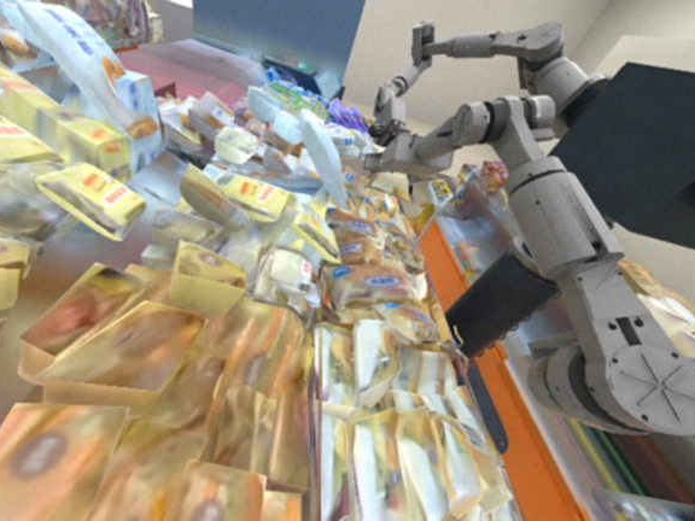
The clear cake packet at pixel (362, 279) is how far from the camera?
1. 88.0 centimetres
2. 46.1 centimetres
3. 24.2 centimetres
2.

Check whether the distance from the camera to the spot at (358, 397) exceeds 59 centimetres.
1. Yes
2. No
2.

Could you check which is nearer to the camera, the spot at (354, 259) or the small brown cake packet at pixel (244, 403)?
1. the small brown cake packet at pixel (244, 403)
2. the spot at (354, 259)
1.

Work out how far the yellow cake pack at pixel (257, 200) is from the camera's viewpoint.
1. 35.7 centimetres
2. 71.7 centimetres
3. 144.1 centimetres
1.

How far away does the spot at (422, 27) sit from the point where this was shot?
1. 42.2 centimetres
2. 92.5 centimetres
2.

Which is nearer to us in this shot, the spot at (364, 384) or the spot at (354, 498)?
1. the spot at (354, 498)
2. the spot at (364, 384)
1.

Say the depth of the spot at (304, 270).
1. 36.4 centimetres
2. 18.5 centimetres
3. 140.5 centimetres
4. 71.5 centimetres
1.

